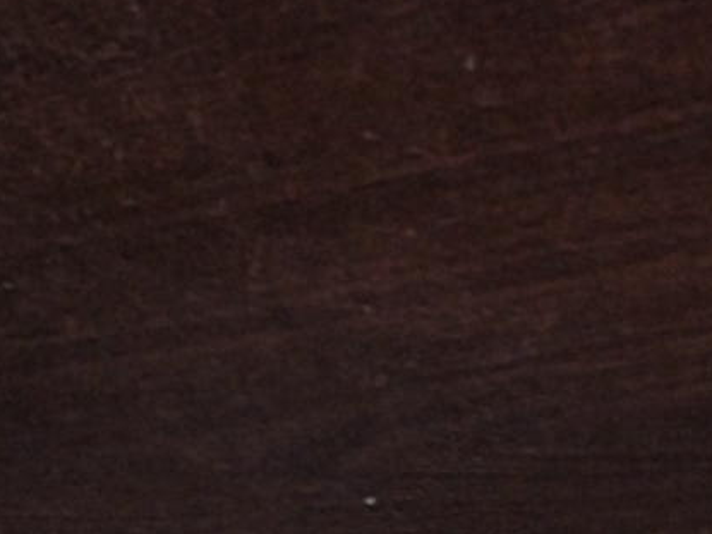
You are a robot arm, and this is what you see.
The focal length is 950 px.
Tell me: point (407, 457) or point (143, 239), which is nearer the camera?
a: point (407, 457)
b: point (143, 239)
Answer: b
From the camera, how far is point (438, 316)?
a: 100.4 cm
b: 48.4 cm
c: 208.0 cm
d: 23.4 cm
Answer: d
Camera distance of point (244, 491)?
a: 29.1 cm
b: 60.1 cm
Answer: a
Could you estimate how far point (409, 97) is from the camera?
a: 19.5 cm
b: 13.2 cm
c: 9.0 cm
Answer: a
